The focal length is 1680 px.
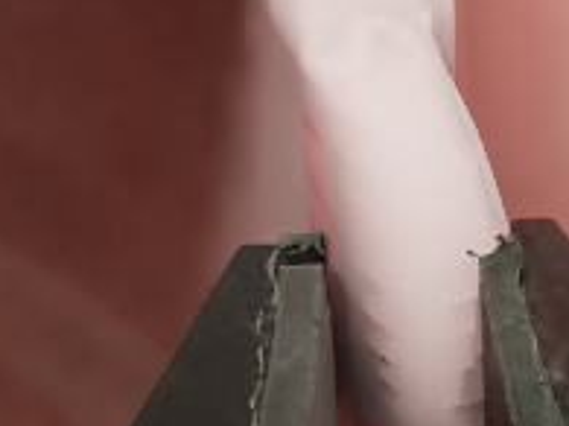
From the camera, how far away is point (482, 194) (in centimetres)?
9.4

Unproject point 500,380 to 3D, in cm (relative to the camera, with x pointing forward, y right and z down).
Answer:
(7.8, 1.0, 0.8)

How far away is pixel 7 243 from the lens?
15.2cm

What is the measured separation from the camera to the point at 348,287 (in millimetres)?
97

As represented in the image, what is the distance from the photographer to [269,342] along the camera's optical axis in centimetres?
8.7

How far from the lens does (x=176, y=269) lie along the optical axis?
0.424ft

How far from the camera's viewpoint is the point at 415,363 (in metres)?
0.094

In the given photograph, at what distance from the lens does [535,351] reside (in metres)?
0.080

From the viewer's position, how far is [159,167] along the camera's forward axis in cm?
12.4

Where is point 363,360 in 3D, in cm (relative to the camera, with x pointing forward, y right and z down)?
(9.9, 0.5, 0.9)

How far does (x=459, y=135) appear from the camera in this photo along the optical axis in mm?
94
